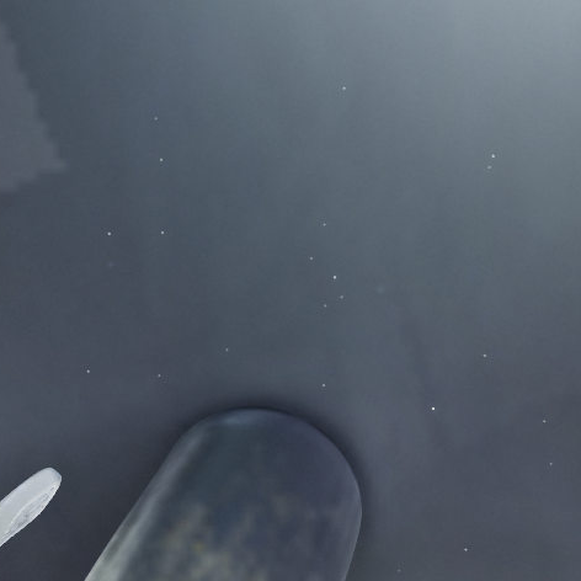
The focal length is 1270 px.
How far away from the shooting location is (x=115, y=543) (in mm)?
460

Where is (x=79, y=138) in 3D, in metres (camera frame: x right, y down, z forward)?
(-0.091, -0.065, 0.562)

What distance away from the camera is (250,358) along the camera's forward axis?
57.0 centimetres

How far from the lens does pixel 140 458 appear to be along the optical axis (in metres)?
0.589

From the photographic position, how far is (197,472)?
502 mm

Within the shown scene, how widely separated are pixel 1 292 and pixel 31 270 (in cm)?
1.8

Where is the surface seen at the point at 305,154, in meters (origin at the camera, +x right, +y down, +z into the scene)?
(0.007, -0.057, 0.547)

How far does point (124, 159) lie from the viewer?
561 mm

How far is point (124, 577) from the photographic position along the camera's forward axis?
41.3cm

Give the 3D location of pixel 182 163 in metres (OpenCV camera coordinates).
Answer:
(-0.046, -0.054, 0.557)

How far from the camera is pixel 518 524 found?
0.565 metres

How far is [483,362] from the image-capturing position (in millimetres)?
552

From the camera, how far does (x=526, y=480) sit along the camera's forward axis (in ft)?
1.838
